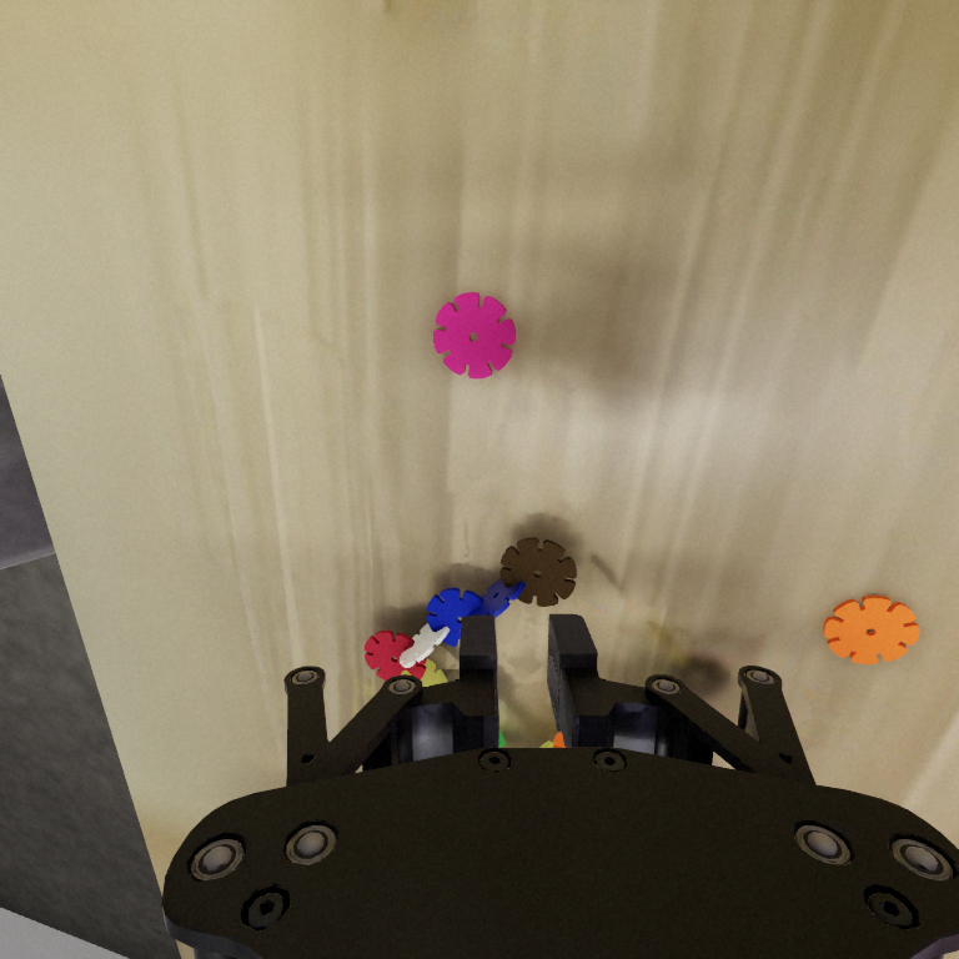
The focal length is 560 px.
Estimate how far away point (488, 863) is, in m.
0.063
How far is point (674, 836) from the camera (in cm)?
6.7
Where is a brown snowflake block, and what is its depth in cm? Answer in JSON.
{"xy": [545, 591], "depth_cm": 23.7}
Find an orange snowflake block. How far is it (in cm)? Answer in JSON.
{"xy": [890, 622], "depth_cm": 22.0}
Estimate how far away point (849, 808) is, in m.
0.071
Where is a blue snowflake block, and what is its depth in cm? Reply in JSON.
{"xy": [441, 609], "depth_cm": 25.5}
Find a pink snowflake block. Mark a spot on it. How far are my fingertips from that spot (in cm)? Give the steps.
Where the fingertips would meet: pixel (521, 652), depth ≈ 13.2 cm
Pink snowflake block: pixel (470, 301), depth ≈ 21.0 cm
Ahead = object depth − fingertip depth = 21.0 − 13.2 = 7.8 cm
Right of the fingertips ≈ -1.3 cm
Down from the fingertips ≈ -10.7 cm
Total distance = √(ahead² + right² + down²) = √(7.8² + (-1.3)² + (-10.7)²) = 13.3 cm
